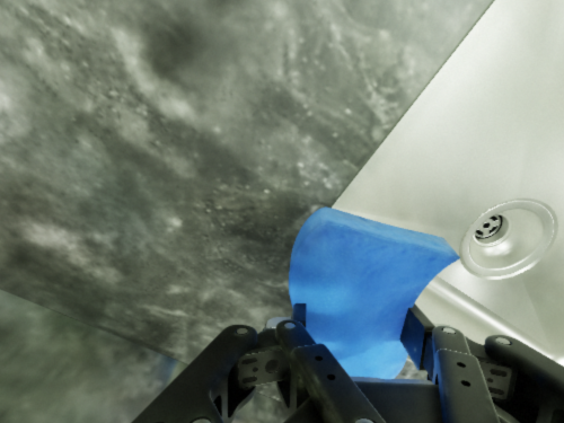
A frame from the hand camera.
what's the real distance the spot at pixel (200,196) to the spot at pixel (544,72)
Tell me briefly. The distance from the spot at pixel (200,196) to the spot at pixel (544,72) is 337 millimeters.
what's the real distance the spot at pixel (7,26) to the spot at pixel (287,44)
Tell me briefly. The distance from the spot at pixel (7,26) to the spot at pixel (287,44) is 135 millimeters.
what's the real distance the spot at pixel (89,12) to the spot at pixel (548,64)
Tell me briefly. The distance from the spot at pixel (89,12) to the spot at pixel (548,64) is 364 millimeters.
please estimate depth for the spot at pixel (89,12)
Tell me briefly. Looking through the camera, the spot at pixel (89,12) is about 149 millimeters away.
